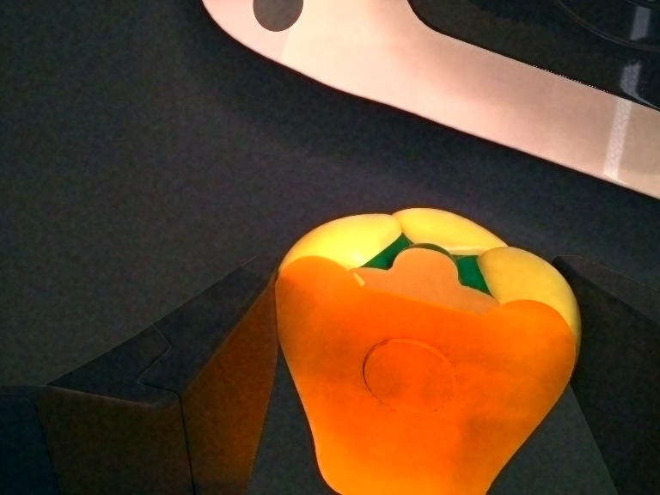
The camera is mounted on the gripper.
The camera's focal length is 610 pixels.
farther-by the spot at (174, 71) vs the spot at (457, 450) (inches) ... 3
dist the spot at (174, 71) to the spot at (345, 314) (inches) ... 5
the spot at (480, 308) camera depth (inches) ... 4
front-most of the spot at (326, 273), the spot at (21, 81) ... spot at (326, 273)
